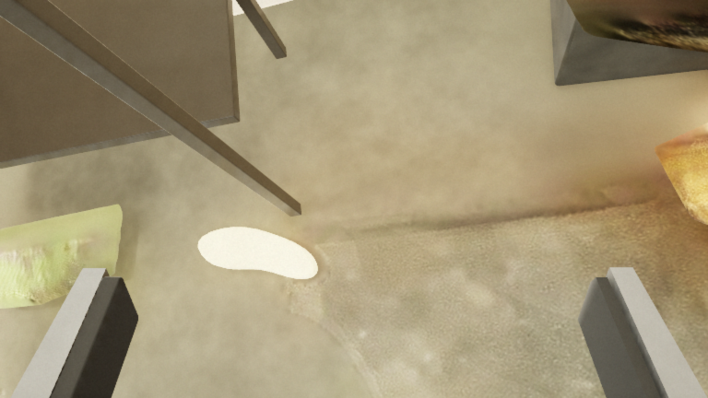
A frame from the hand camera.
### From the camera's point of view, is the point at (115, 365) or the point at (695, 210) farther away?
the point at (695, 210)

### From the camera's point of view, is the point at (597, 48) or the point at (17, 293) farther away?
the point at (17, 293)

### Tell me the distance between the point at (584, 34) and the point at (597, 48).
7.5 cm

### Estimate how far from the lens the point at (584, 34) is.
109.5 cm

